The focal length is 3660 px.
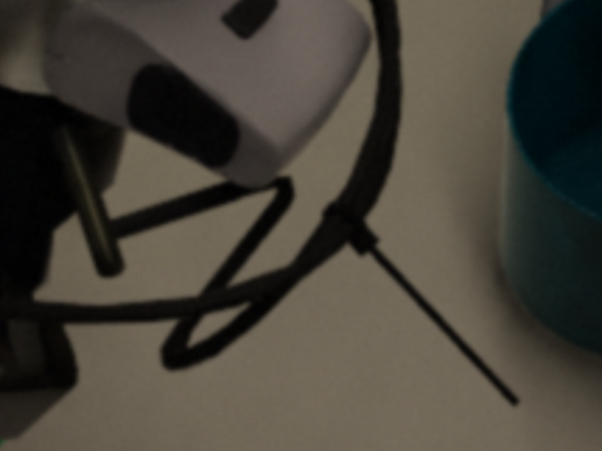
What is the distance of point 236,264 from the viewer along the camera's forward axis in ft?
3.166

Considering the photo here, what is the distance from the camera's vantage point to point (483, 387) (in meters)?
1.241

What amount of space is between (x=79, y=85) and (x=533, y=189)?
277 mm

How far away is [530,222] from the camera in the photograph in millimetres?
1213

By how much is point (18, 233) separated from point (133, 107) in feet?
0.236

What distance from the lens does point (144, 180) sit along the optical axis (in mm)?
1288

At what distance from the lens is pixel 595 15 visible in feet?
4.094

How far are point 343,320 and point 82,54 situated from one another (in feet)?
1.063

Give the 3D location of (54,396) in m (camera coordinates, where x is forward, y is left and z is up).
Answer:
(1.026, 0.069, -0.048)

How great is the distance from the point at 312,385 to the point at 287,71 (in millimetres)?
294

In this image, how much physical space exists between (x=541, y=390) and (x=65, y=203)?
0.279 meters

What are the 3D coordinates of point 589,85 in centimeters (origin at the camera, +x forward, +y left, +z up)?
(127.4, -10.0, 4.9)

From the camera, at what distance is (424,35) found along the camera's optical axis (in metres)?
1.327

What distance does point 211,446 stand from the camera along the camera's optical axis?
1.226 metres

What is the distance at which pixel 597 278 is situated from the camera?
1205 mm

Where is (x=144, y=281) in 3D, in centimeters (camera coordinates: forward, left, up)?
(126.4, 5.4, -1.9)

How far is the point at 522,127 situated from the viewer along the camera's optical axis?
1.253 meters
